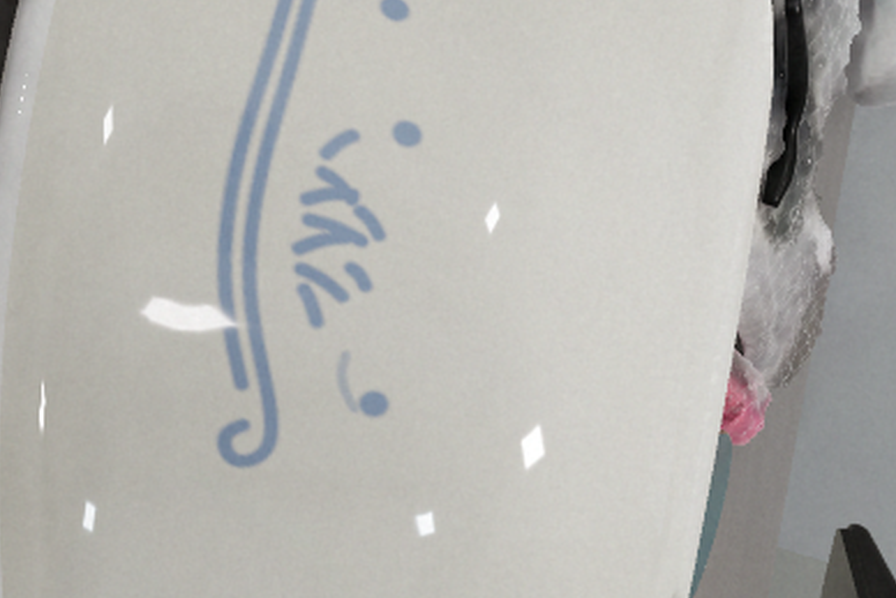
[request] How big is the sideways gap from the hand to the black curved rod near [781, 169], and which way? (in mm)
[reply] Just about 85 millimetres to the right.
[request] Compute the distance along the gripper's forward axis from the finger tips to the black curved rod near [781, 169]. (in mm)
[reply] The black curved rod near [781, 169] is 252 millimetres ahead.
